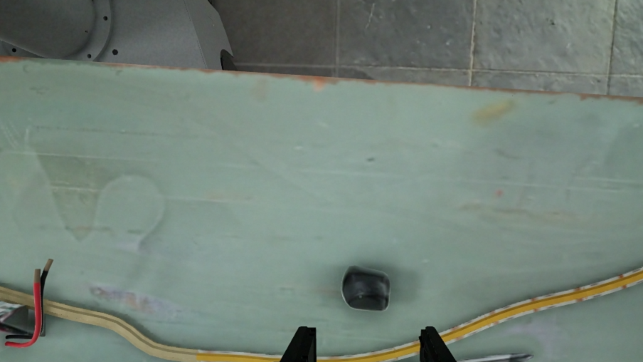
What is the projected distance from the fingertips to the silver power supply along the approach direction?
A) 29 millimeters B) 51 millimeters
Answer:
B) 51 millimeters
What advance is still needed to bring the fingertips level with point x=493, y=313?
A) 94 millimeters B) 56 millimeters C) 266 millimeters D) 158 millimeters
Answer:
B) 56 millimeters
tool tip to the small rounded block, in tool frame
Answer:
right 5 millimeters, up 5 millimeters, forward 44 millimeters
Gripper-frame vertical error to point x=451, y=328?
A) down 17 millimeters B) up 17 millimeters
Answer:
A) down 17 millimeters
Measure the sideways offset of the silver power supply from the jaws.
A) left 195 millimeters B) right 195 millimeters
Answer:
A) left 195 millimeters
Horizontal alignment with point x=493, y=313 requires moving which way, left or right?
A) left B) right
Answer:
B) right
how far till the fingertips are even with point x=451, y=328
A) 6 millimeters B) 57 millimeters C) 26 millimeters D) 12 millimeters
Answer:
B) 57 millimeters
